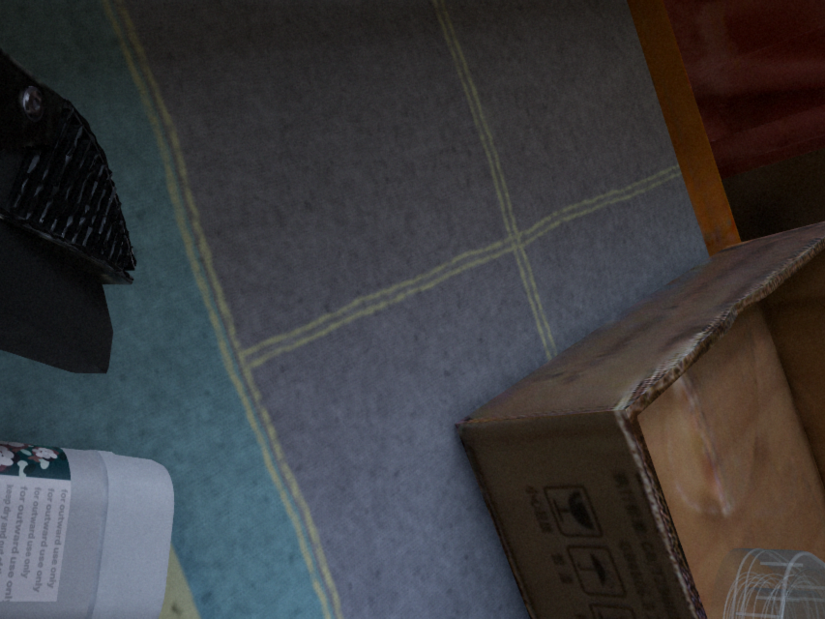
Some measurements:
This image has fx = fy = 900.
my fingertips and the spot at x=639, y=545: how far apart?
A) 18.3 inches
B) 28.9 inches
C) 11.6 inches
D) 7.3 inches

D

Hey, is the spot at x=601, y=571 within 20 inches of your fingertips right now?
A) No
B) Yes

B

How far apart are the fingertips and the spot at x=690, y=324?
A) 28.6 inches
B) 16.7 inches
C) 9.8 inches

C

